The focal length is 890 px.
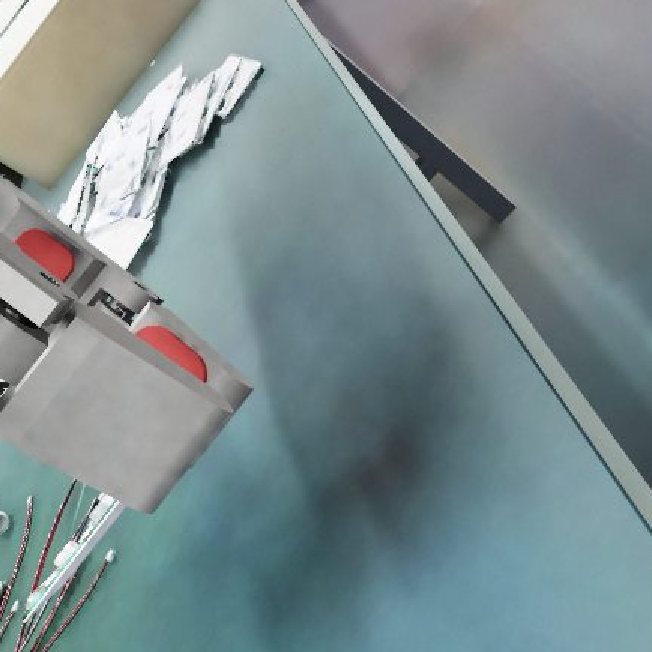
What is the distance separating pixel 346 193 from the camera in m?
0.423

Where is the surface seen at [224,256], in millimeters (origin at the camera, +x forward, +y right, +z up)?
(493, -55, 38)

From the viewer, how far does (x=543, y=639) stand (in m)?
0.227

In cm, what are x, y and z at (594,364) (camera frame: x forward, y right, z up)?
(121.5, 37.2, -5.3)

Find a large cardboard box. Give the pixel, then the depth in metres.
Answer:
[15, 93], 0.817 metres

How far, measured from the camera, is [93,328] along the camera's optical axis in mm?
217

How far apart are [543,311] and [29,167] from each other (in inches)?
31.05

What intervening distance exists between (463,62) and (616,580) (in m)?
1.794

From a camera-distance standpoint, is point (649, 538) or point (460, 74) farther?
point (460, 74)

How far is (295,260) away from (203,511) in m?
0.125

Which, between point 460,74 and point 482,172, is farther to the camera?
point 460,74

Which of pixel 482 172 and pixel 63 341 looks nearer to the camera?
pixel 63 341

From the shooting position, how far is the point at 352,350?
1.167 feet

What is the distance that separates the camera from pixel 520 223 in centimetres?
148.2

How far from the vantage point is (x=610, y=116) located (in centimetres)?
143.6

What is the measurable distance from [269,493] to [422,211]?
0.424 ft

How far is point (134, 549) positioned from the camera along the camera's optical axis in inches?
16.20

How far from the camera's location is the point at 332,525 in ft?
1.028
